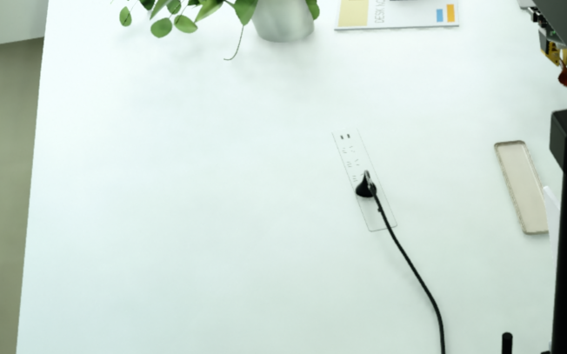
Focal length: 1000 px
how far away is the printed magazine at (x=382, y=11) from the camera in this shot
Answer in feet.
=> approximately 7 ft
how far away is the black power cable at (x=443, y=352) from the camera in this shot
Answer in feet.
=> approximately 4 ft
how far away is the surface at (x=118, y=310) from the camera in this shot
Answer in feet.
=> approximately 5 ft
how far away is the cutlery case lid at (x=523, y=170) from the camera in this shot
Answer in feet.
=> approximately 5 ft
how far away is the surface at (x=278, y=347) from the camera in this shot
Answer in feet.
=> approximately 5 ft
how far away is the surface at (x=69, y=245) from the camera in this shot
Answer in feet.
=> approximately 5 ft
